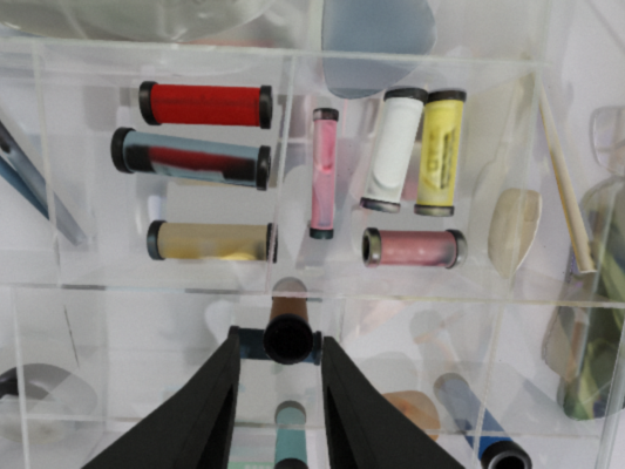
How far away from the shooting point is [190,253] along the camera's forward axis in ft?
0.46

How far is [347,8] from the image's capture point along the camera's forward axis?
13.2 centimetres

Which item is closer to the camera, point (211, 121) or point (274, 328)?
point (274, 328)

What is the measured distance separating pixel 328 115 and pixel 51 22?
0.11 m

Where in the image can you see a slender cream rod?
(554, 148)

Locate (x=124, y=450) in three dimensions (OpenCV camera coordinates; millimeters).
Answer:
(-31, 36, 50)

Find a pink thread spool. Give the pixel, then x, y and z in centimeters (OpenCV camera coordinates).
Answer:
(418,242), at (4.8, 0.3, 14.9)

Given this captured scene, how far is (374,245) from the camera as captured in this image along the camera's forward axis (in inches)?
5.72

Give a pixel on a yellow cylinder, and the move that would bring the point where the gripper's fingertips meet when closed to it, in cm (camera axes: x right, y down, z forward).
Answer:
(440, 143), offset (6.6, -7.9, 3.6)

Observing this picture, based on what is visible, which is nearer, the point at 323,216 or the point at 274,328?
the point at 274,328

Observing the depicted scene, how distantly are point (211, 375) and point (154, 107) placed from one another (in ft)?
0.37

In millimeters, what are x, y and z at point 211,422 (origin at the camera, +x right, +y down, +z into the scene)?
(-23, 42, 69)

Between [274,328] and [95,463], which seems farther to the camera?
[274,328]

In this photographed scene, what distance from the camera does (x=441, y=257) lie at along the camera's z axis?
15.0cm

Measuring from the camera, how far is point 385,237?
14.9cm

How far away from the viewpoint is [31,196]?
0.14m

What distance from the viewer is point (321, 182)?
5.76 inches

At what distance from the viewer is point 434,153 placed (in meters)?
0.14

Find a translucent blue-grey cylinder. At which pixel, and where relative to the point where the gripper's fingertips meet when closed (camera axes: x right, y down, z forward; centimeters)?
(246,168), offset (-1.8, -6.8, 2.8)

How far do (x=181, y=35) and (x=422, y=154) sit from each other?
113 millimetres

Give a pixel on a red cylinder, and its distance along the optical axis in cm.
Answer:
(167, 108), 13.0 cm

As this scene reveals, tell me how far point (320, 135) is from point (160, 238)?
0.284 ft

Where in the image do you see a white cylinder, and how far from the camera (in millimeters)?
(392, 158), 141 millimeters
